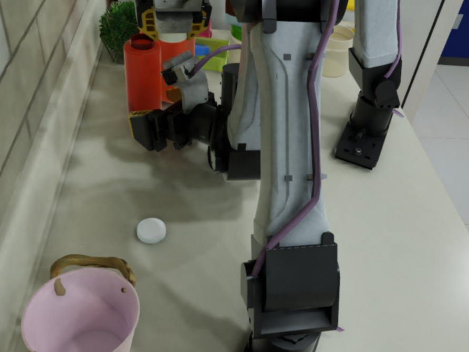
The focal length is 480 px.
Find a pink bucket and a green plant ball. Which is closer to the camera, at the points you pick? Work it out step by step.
Pink bucket: at (88, 320), depth ≈ 50.9 cm
Green plant ball: at (118, 23), depth ≈ 88.0 cm
Compare the depths: 50.9 < 88.0
Closer: pink bucket
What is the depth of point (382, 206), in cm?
72.8
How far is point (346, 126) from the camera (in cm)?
83.4
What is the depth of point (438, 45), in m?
1.263
